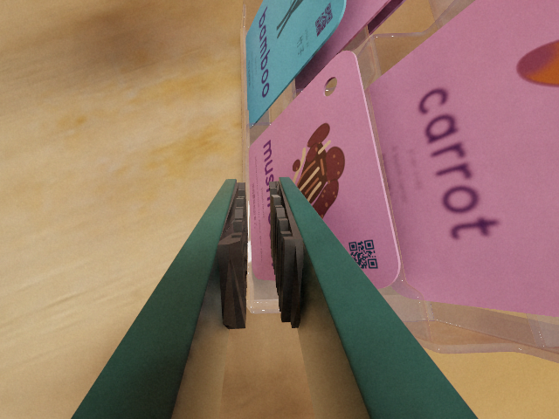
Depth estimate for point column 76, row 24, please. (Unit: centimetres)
15.6
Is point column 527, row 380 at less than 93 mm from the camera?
no
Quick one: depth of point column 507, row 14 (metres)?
0.059
